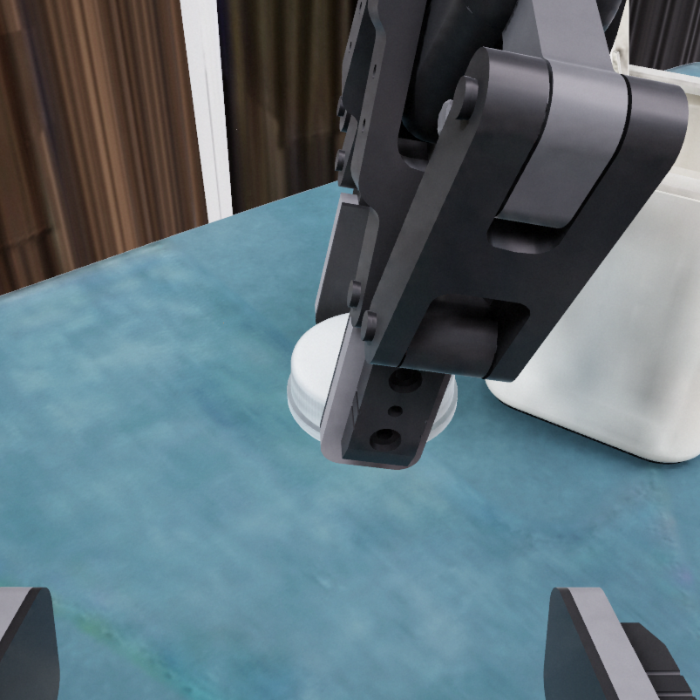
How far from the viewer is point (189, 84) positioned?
1.098m

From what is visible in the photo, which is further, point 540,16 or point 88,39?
point 88,39

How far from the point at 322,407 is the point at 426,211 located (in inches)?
3.32

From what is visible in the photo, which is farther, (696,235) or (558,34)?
(696,235)

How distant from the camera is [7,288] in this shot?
2.758 ft

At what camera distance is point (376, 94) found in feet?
0.445

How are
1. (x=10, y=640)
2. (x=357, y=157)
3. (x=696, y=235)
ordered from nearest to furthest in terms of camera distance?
1. (x=10, y=640)
2. (x=357, y=157)
3. (x=696, y=235)

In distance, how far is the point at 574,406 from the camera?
0.470 metres

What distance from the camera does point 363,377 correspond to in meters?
0.165

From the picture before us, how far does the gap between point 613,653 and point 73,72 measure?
88.1cm

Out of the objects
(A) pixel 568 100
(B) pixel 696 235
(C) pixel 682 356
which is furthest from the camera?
(C) pixel 682 356

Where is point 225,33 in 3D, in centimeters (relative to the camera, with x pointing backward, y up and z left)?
(-109.5, 41.3, 16.3)

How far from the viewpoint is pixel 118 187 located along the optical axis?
993 mm

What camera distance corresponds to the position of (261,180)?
4.045 feet

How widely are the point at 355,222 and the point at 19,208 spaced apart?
72.0 centimetres

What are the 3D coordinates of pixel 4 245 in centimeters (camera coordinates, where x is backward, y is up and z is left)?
(-82.2, 10.2, 33.8)

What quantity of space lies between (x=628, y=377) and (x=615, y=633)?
33.8 centimetres

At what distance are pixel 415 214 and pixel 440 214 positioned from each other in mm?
13

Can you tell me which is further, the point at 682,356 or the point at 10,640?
the point at 682,356

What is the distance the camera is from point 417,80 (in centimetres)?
13.5

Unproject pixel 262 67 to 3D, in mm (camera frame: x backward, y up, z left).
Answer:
(-1131, 380, 117)

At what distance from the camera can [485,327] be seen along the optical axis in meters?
0.136

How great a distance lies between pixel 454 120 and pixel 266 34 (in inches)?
42.50
